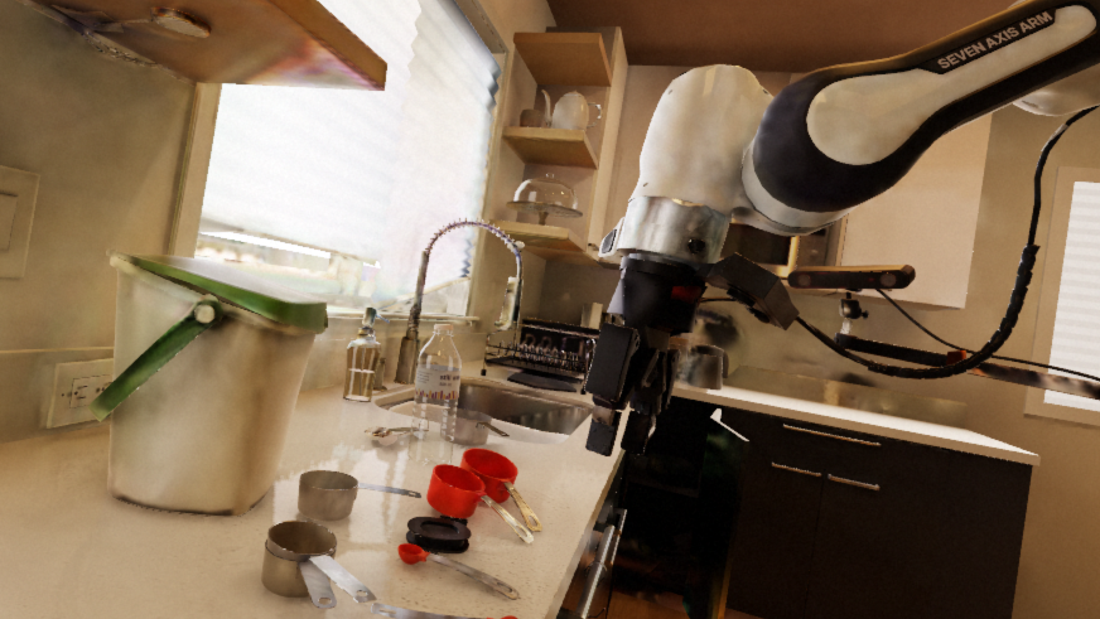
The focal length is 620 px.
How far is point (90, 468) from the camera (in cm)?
67.2
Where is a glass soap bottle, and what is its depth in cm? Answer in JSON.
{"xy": [358, 351], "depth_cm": 123.4}
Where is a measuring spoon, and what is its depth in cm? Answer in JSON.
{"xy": [405, 554], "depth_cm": 55.4}
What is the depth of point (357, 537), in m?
0.601
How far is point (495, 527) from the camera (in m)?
0.684
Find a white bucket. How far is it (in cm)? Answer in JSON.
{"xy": [188, 352], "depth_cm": 57.3}
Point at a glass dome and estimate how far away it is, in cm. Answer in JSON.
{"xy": [558, 189], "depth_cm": 231.9}
